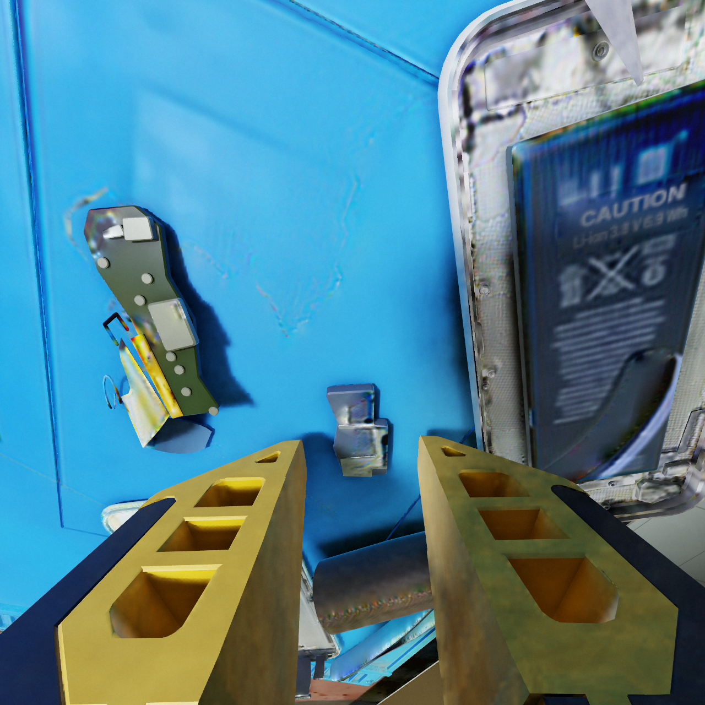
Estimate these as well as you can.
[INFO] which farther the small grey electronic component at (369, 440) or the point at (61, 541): The point at (61, 541).
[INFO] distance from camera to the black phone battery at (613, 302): 2.8 inches.
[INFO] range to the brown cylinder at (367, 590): 4.4 inches.
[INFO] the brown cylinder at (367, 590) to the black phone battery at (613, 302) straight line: 4.5 inches.
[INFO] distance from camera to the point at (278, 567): 2.3 inches.
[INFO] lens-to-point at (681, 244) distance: 2.5 inches.
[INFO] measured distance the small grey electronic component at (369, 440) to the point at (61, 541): 5.4 inches.
